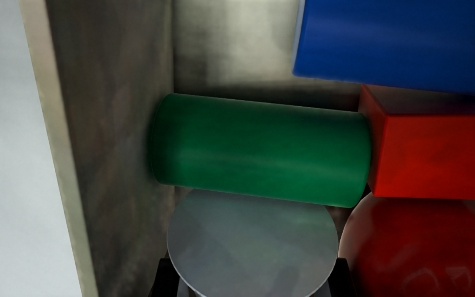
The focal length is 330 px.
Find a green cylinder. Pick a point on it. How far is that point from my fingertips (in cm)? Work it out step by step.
Where the fingertips would meet: at (251, 270), depth ≈ 10.8 cm
Green cylinder: at (217, 127), depth ≈ 9.1 cm
Forward = object depth - fingertip depth = 9.1 - 10.8 = -1.7 cm
Right of the fingertips ≈ -1.0 cm
Down from the fingertips ≈ -4.6 cm
Straight-line distance = sqrt(forward^2 + right^2 + down^2) = sqrt((-1.7)^2 + (-1.0)^2 + (-4.6)^2) = 5.0 cm
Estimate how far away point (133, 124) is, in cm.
8.2
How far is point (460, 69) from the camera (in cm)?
7.4
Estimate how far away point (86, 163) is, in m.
0.062
